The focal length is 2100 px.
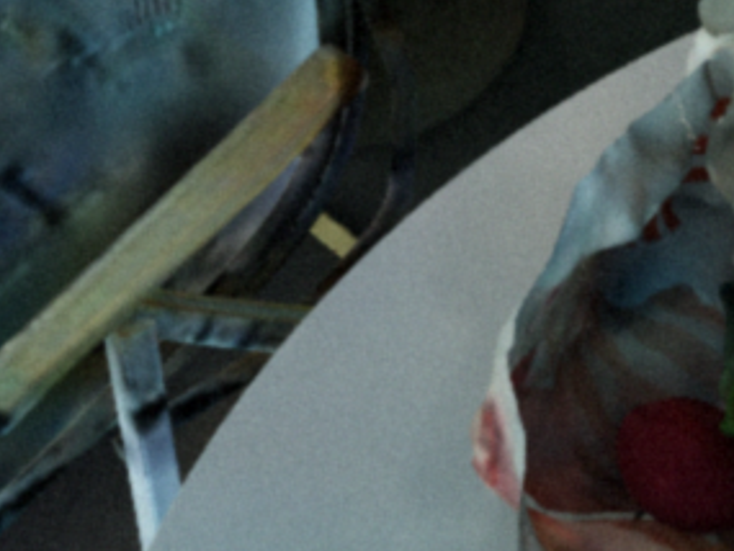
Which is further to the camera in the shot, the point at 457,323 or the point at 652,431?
the point at 457,323

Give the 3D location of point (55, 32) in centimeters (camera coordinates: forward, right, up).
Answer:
(200.3, -29.9, 23.3)

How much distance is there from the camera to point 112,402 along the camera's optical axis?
1696 mm

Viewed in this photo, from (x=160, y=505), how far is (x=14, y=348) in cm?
18.9

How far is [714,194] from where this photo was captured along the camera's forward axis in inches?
44.80

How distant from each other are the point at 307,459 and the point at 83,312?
453mm

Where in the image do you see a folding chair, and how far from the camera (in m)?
(91, 148), 1.951 m

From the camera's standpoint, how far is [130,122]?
1938mm

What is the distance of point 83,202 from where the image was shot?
192.0 centimetres

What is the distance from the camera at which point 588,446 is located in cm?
108.7

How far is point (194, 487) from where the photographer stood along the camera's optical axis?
46.33 inches

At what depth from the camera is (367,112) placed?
7.509ft

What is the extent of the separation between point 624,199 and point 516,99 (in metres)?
1.335

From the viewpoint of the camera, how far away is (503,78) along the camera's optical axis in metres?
2.326

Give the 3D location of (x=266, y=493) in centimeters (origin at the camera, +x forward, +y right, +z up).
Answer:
(115.5, -5.5, -12.0)

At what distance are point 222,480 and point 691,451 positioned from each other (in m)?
0.300
